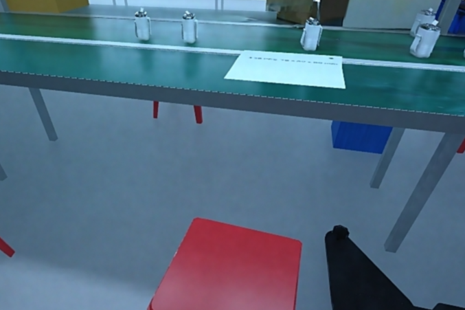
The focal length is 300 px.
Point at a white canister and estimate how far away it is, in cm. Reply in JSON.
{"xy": [143, 23], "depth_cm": 102.7}
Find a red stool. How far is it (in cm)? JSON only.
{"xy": [227, 299], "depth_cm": 60.4}
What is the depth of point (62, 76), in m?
0.779
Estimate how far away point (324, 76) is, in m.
0.774
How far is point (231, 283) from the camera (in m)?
0.632
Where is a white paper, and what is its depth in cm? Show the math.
Location: (326, 71)
Edge pixels: (234, 63), (342, 72)
Apparent size = sqrt((342 - 234)**2 + (72 - 63)**2) = 108 px
Actual size ~ 29.6 cm
Depth = focal length * actual size / apparent size = 300 * 29.6 / 108 = 82.2 cm
